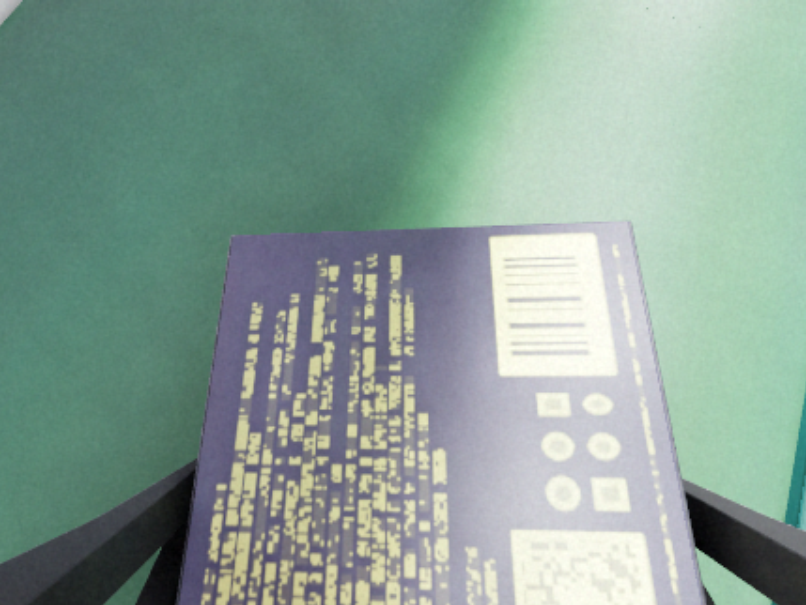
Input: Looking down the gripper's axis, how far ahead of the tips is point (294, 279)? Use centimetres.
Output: 1 cm.
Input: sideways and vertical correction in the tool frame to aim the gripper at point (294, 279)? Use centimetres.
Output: Left 3 cm, up 5 cm.
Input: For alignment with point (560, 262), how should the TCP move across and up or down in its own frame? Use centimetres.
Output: Right 3 cm, up 5 cm.
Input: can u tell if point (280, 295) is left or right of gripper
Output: Left.
